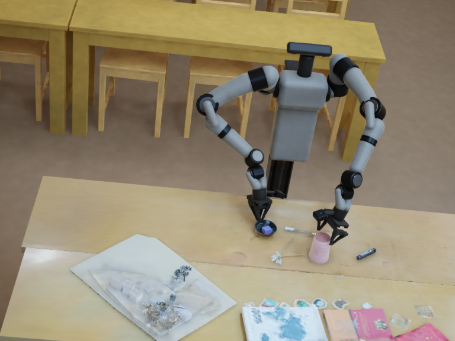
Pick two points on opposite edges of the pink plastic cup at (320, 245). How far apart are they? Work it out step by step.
Real size: about 12.3 cm
Opposite edges: (316, 263), (324, 232)
Size in pixels = sqrt((324 - 316)^2 + (263 - 232)^2) = 32 px
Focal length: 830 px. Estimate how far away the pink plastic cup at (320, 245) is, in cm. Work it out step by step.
Distance = focal length * real size / size in pixels = 830 * 12.3 / 32 = 319.0 cm
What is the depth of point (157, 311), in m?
2.90
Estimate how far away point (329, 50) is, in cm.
325.9
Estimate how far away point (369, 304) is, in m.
3.08
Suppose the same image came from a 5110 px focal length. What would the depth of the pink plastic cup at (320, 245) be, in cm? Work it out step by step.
Distance = focal length * real size / size in pixels = 5110 * 12.3 / 32 = 1964.2 cm
